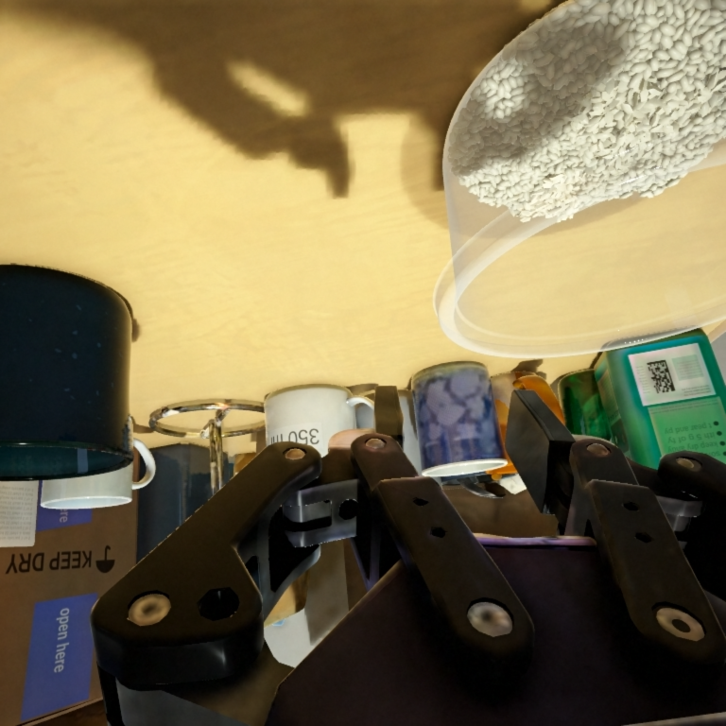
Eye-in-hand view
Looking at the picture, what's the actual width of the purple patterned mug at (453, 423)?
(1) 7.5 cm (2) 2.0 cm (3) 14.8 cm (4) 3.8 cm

(1) 7.5 cm

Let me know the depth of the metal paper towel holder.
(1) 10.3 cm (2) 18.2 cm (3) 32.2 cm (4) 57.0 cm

(4) 57.0 cm

